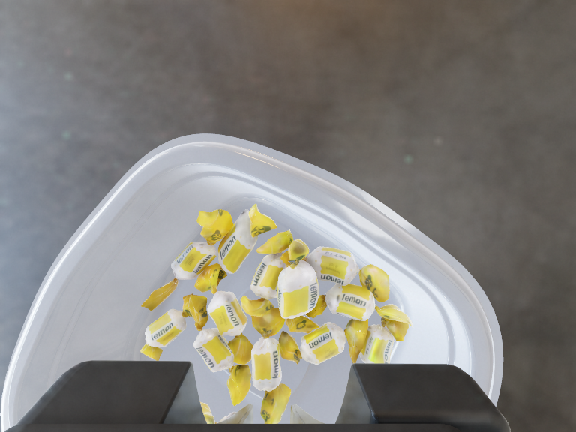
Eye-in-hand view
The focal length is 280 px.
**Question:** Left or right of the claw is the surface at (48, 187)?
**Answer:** left

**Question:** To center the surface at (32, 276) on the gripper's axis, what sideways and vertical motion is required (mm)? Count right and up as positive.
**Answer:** (-151, 46)

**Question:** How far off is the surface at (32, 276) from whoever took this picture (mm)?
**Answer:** 176

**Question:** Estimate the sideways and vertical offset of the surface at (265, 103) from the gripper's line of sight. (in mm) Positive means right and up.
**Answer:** (-4, 149)

